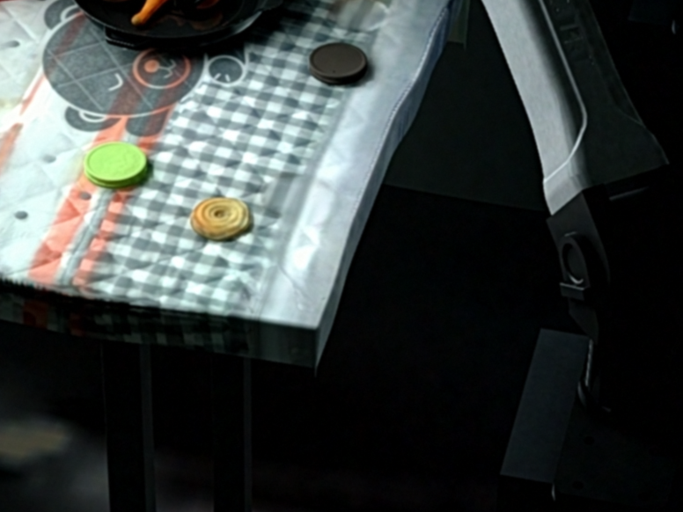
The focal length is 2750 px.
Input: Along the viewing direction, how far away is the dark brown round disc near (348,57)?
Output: 2.00m
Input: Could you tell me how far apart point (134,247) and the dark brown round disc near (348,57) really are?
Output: 0.25m
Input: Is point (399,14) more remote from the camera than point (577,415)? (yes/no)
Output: yes
